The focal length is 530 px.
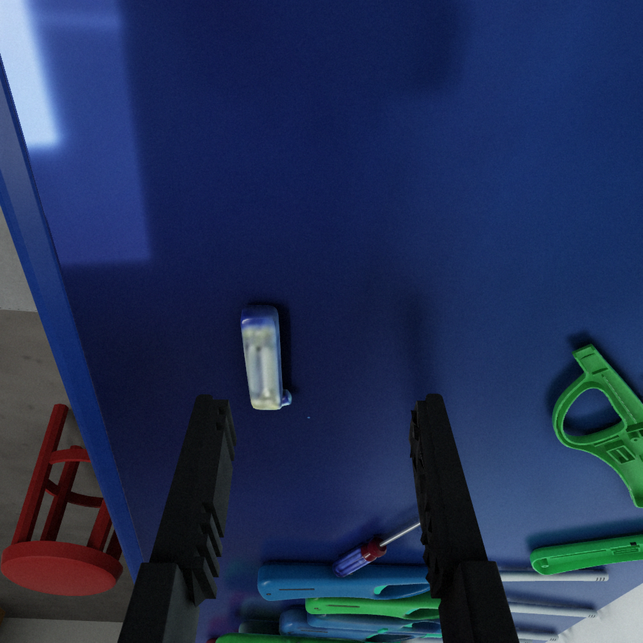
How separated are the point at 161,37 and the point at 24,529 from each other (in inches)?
58.93

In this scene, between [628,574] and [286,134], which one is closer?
[286,134]

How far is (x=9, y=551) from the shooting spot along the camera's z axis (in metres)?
1.29

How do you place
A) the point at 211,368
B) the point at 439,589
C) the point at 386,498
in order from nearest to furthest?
the point at 439,589 < the point at 211,368 < the point at 386,498

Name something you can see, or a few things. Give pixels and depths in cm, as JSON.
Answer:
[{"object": "green shell", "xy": [617, 442], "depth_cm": 27.4}, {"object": "blue lighter", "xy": [270, 582], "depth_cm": 38.8}, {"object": "whitish gas tank", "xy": [259, 333], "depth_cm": 20.7}]

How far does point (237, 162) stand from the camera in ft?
0.54

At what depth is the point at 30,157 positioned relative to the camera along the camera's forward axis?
16.4 centimetres

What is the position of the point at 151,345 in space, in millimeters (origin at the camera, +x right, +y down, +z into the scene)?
(-73, 10, 227)

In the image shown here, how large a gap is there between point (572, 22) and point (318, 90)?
68mm

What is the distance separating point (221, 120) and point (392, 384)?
0.14 m

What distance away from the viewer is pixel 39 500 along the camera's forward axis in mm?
1380

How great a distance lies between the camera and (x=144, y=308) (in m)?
0.21

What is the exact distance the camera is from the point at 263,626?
0.50m

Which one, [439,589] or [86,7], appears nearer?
[439,589]

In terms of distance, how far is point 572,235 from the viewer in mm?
185

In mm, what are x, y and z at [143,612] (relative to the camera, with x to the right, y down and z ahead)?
(-28, 45, 83)

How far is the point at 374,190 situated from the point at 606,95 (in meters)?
0.07

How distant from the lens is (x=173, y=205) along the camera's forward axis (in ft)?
0.58
